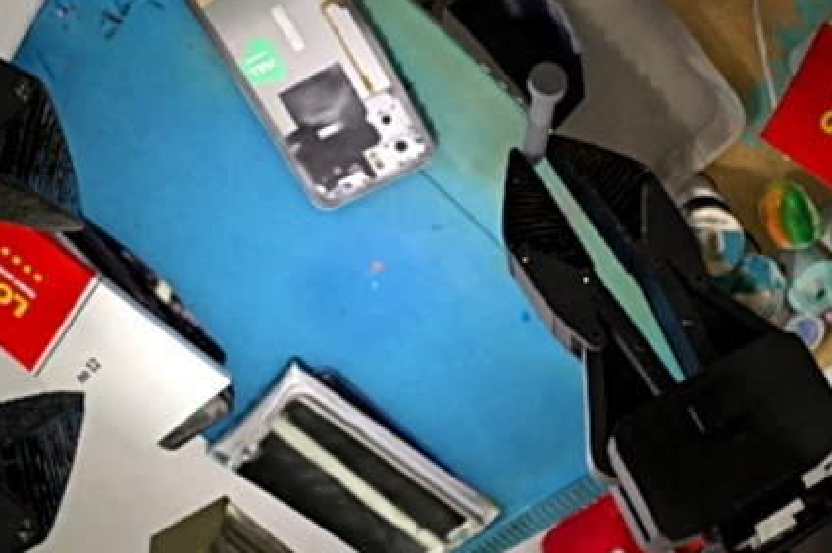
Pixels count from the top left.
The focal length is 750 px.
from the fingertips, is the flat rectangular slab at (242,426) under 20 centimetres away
No.
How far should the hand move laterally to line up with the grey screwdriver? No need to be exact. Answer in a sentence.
Measured sideways from the fingers, the position of the grey screwdriver is 14 centimetres to the right.
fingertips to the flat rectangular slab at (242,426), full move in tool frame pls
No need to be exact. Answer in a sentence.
Move 1 centimetre to the left, 7 centimetres down and 26 centimetres forward.
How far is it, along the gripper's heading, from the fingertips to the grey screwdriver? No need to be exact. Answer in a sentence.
The forward offset of the grey screwdriver from the gripper's fingertips along the tool axis is 5 centimetres.
